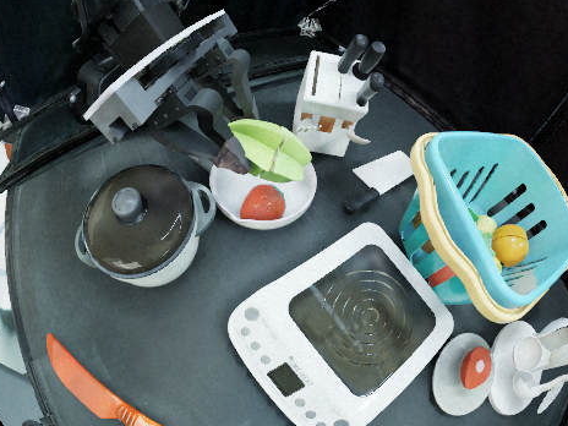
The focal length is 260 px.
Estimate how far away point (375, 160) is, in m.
0.361
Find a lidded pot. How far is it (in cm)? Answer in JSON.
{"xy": [148, 235], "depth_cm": 18.2}
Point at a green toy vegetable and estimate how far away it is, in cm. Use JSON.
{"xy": [267, 134], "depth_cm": 19.7}
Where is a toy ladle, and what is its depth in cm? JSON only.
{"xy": [526, 350], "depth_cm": 17.5}
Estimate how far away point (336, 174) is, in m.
0.337
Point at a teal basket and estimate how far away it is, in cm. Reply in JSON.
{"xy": [544, 187], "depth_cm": 24.0}
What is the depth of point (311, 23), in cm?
59.2
